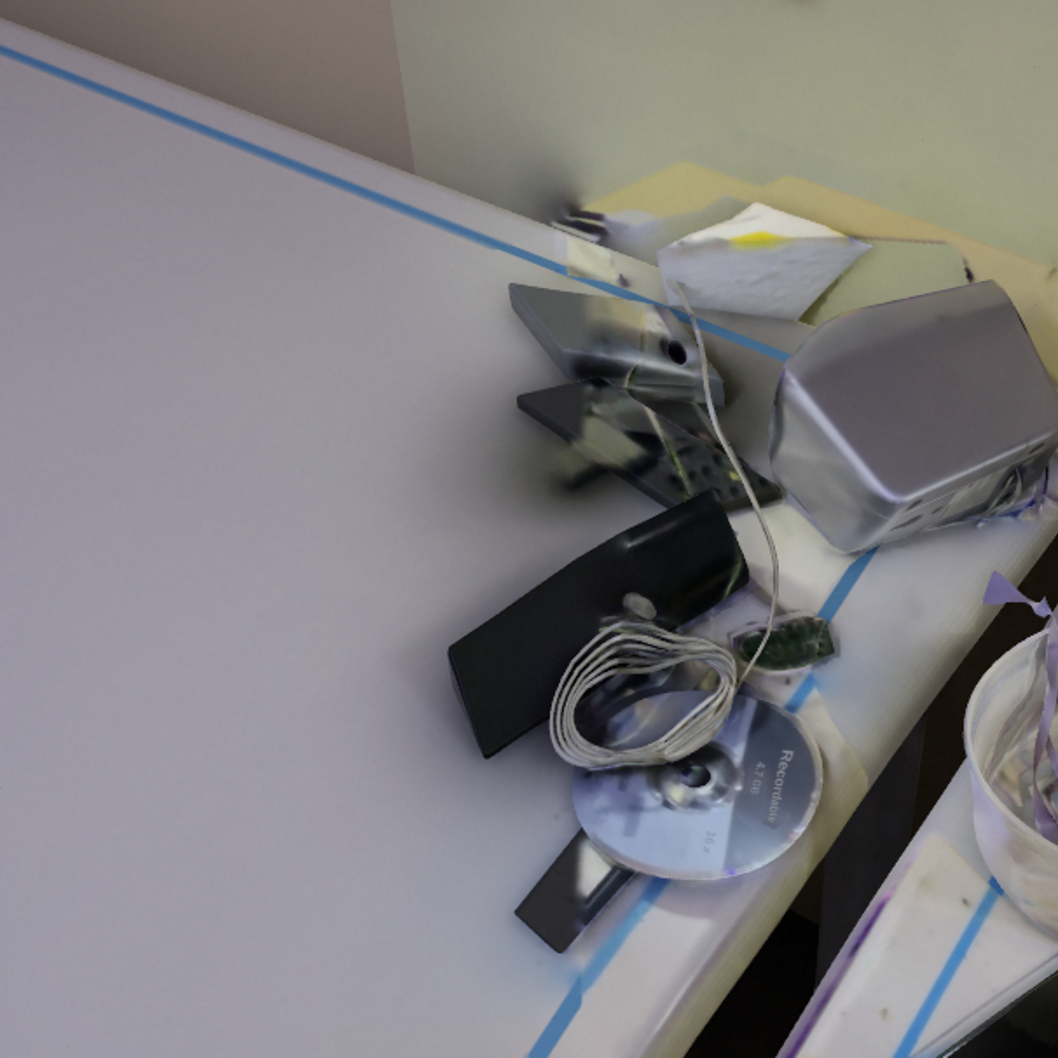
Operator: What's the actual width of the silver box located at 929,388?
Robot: Something like 160mm.
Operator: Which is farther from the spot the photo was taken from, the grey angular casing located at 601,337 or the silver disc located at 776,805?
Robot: Looks like the grey angular casing.
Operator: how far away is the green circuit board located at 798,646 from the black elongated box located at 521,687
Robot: ~149mm
